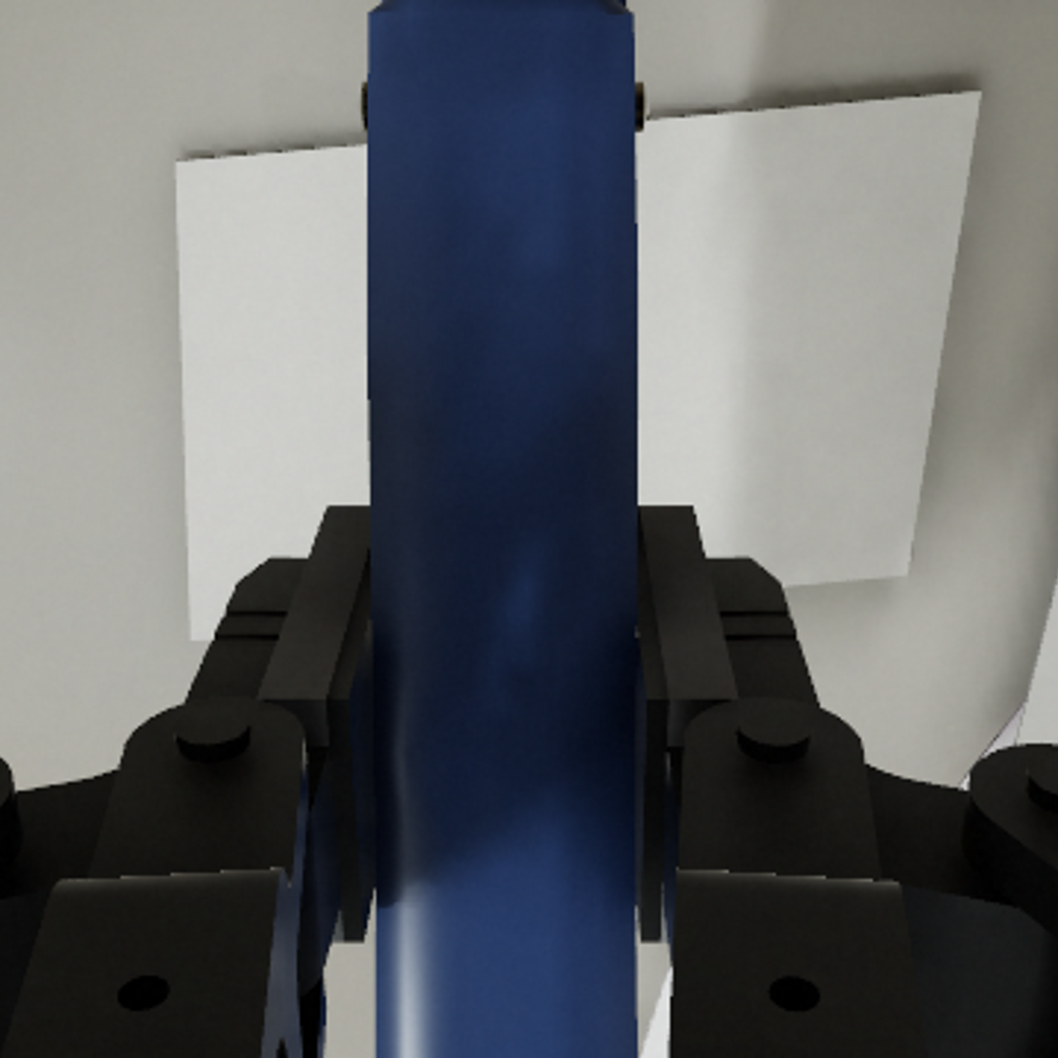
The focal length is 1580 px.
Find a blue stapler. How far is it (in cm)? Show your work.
Pixel: (474, 718)
Edge pixels: (370, 529), (637, 529)
Apparent size = 637 - 370 = 267 px
Real size ≈ 2.1 cm
Distance = focal length · real size / apparent size = 1580 · 2.1 / 267 = 12.4 cm
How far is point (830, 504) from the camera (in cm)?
22.0
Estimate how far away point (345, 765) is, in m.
0.115
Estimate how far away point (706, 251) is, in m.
0.205
